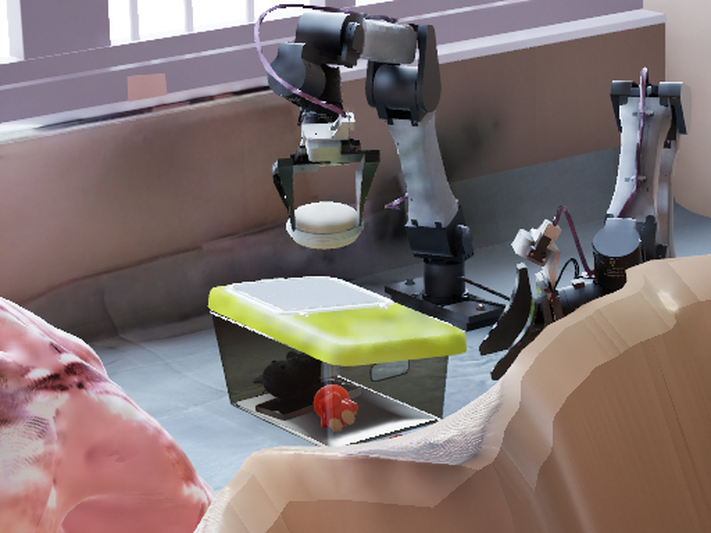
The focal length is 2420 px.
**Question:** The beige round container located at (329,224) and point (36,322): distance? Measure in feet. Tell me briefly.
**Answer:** Roughly 2 ft in a straight line.

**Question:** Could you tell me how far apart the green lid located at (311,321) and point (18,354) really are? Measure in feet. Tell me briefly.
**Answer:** Estimated: 2 ft.

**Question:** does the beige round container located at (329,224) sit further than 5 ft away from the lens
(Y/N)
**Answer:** Y.

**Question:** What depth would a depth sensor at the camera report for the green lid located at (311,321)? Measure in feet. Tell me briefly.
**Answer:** That's 10 ft.

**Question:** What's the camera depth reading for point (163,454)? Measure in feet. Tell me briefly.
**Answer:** 9 ft from the camera.

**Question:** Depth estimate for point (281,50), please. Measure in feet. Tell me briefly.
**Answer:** That's 10 ft.

